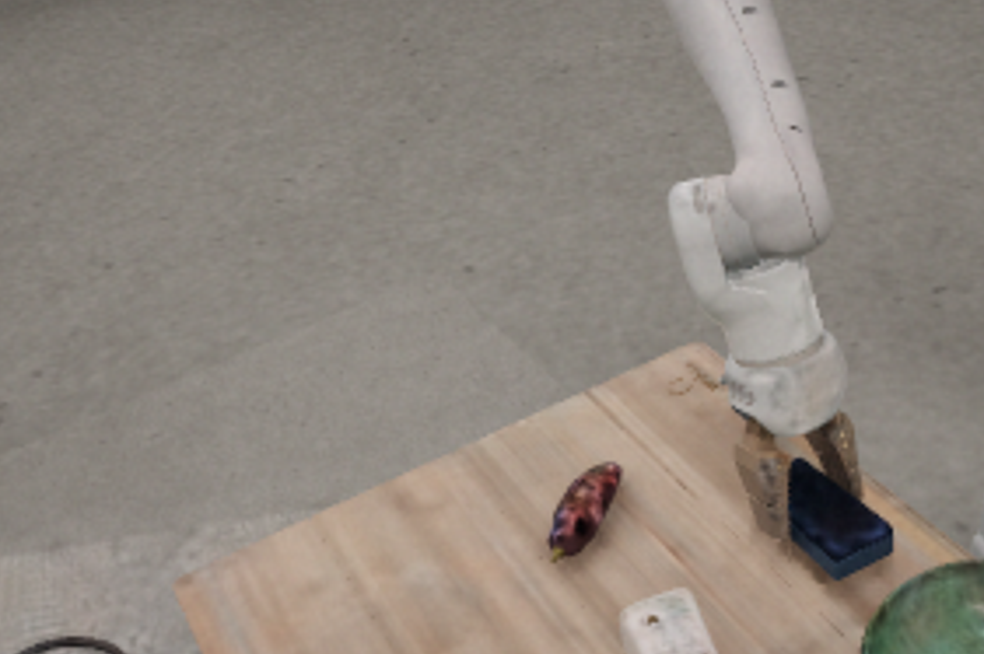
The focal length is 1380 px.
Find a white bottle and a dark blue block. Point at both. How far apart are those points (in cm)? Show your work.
White bottle: at (670, 645), depth ~ 107.4 cm
Dark blue block: at (838, 540), depth ~ 114.4 cm
Offset in the image plane ~ 15.8 cm
Depth offset = 114.4 - 107.4 = 7.0 cm
Distance = sqrt(offset in the image plane**2 + depth offset**2) = sqrt(15.8**2 + 7.0**2) = 17.3 cm
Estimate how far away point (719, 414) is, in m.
1.40
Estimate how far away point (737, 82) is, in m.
1.10
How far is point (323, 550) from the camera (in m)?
1.31
